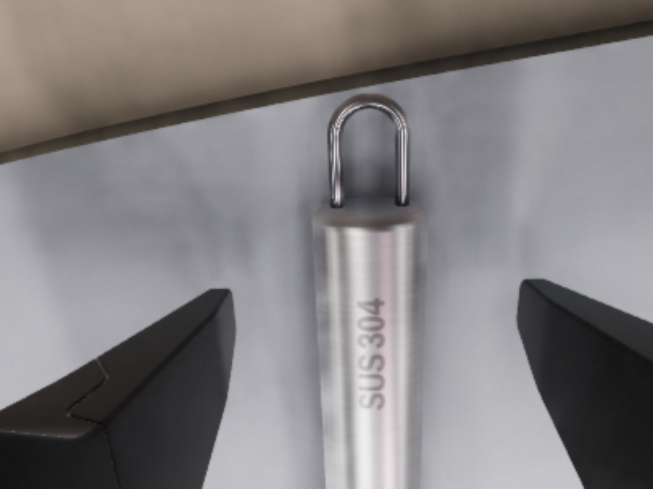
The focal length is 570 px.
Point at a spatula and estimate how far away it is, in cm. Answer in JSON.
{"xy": [365, 367], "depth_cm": 11.3}
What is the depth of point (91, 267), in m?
0.124
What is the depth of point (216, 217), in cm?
11.8
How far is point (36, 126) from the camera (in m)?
0.131
